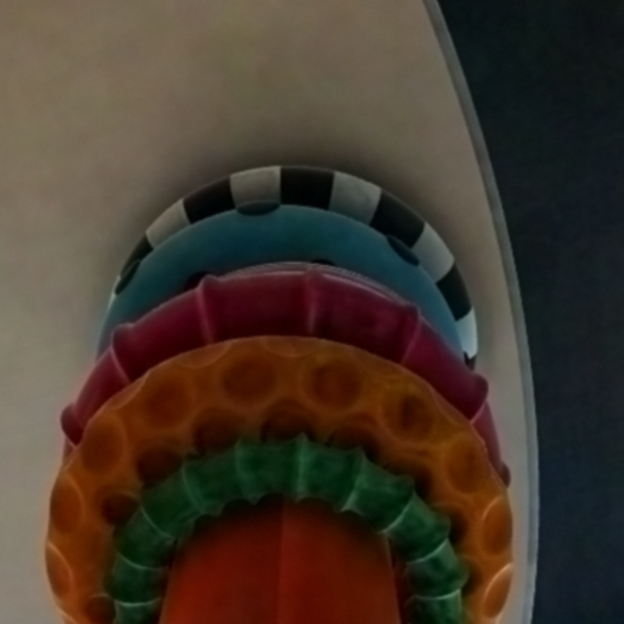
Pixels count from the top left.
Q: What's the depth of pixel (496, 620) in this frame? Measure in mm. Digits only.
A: 172
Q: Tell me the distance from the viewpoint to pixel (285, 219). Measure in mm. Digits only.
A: 224
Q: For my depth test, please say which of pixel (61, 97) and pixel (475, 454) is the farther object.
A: pixel (61, 97)
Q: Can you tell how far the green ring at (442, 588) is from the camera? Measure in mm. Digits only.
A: 154
